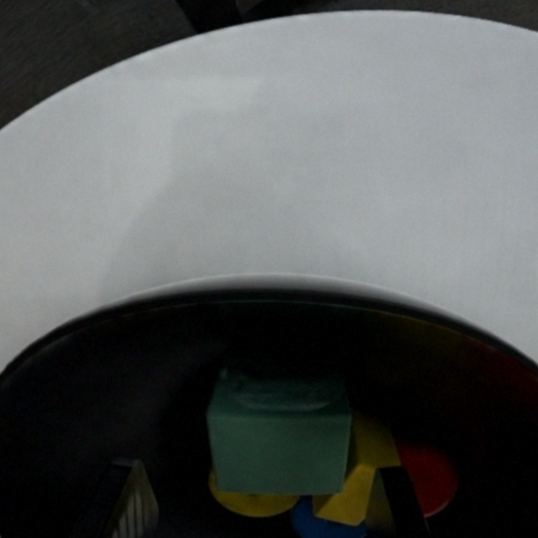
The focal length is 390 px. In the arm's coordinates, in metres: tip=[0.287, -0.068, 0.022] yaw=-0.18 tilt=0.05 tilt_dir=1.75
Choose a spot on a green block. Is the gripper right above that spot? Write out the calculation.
Green block: pixel (290, 412)
Where the gripper would land: (265, 439)
Offset right in the image: about 0.006 m
Offset up in the image: about 0.008 m
Image right, in the arm's axes = (cos(yaw), sin(yaw)) = (cos(-0.18), sin(-0.18)) = (0.984, -0.179)
Image up, in the arm's axes = (-sin(yaw), cos(yaw)) = (0.179, 0.984)
Move = offset right * image right + offset up * image up = 0.006 * (0.984, -0.179) + 0.008 * (0.179, 0.984) = (0.007, 0.007) m
New position = tip + move = (0.287, -0.068) + (0.007, 0.007) = (0.294, -0.061) m
Length of the move = sqrt(0.007^2 + 0.007^2) = 0.010 m
Lined up (within 0.02 m)? 0.010 < 0.02, so yes
